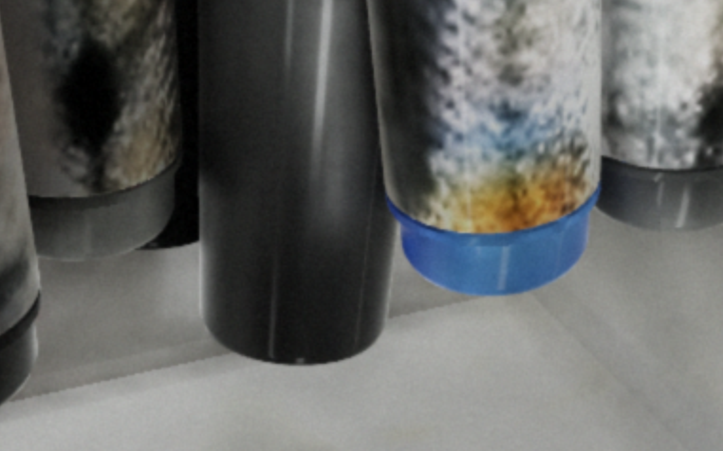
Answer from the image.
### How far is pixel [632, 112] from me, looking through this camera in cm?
It's 9.9 cm away.

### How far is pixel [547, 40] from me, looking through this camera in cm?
It's 9.0 cm away.

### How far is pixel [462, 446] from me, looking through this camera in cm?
It's 13.7 cm away.

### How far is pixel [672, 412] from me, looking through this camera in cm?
It's 13.8 cm away.

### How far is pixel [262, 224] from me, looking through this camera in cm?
It's 10.6 cm away.

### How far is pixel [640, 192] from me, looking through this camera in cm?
It's 10.3 cm away.

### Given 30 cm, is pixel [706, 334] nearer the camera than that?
yes

